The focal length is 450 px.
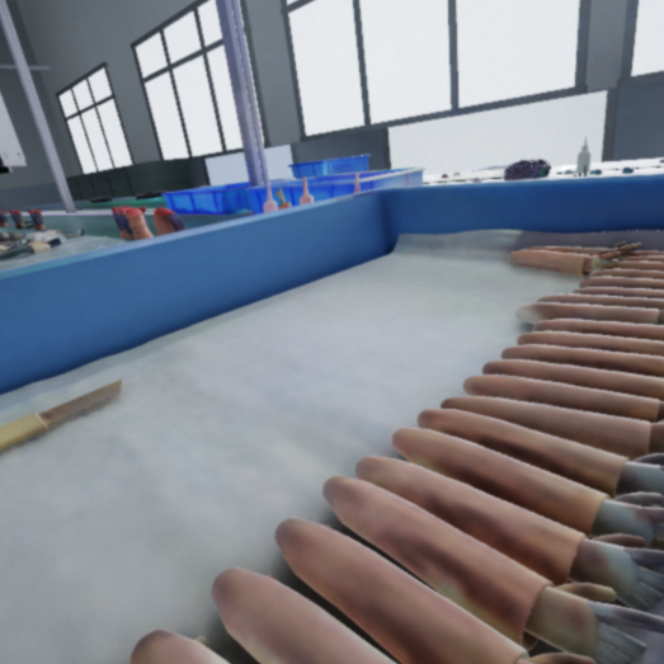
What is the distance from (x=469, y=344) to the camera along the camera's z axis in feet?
0.779

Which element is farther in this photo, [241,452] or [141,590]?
[241,452]

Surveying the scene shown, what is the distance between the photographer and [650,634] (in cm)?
8.4

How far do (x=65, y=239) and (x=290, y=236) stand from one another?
1032mm

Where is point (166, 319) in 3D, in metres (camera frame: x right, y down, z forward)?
(-0.119, -0.009, 0.327)

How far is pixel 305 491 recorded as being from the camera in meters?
0.151

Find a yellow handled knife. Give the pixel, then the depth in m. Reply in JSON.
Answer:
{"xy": [32, 427], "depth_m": 0.210}

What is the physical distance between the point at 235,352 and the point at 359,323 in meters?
0.080

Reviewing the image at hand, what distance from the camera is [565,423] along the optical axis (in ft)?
0.469

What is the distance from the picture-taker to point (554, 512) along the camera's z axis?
0.112 m

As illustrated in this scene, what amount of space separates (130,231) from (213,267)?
82.3cm

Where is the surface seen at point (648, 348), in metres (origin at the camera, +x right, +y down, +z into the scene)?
(0.131, 0.007, 0.180)

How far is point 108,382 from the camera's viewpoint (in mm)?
256

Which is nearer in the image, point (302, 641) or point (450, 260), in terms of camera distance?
point (302, 641)

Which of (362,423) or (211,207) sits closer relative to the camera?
(362,423)

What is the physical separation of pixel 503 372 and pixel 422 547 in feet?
0.325

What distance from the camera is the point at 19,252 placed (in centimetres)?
98.7

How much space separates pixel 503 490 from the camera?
0.122m
